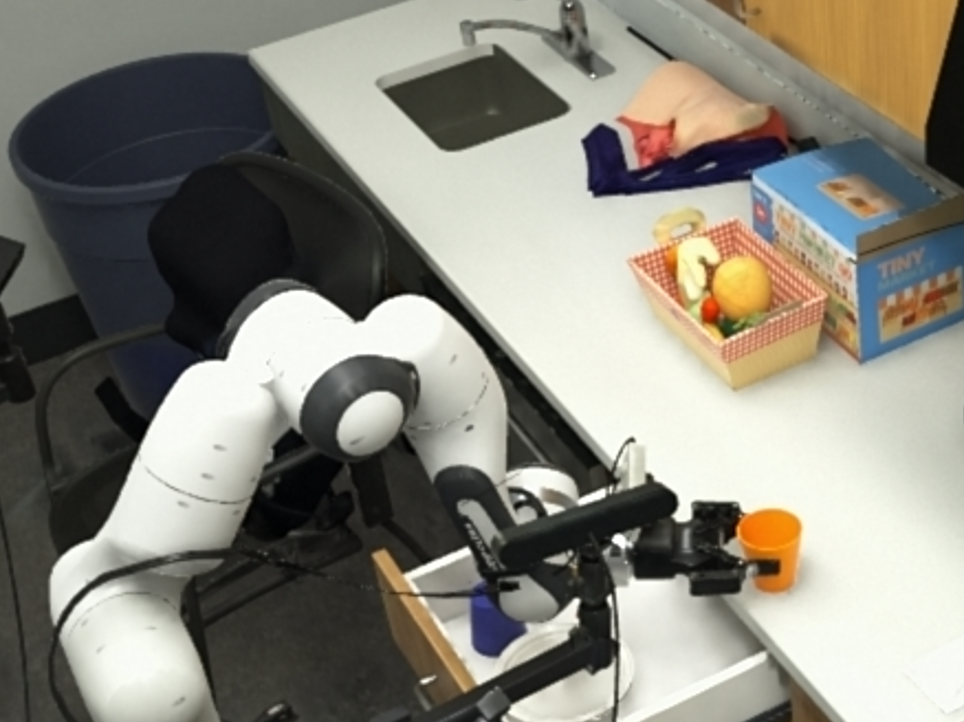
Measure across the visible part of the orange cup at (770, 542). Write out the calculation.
Actual span ≈ 10.0 cm
Edges: (770, 508), (770, 594)
Span in pixels = 594 − 508 = 86 px
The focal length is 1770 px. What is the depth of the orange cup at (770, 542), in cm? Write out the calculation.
Distance from the camera = focal length × actual span ÷ span in pixels = 1770 × 10.0 ÷ 86 = 205.8 cm
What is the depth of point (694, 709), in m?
2.06
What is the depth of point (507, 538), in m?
1.58
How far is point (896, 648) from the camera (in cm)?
198.5
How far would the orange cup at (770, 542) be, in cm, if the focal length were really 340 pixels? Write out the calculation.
Distance from the camera = focal length × actual span ÷ span in pixels = 340 × 10.0 ÷ 86 = 39.5 cm
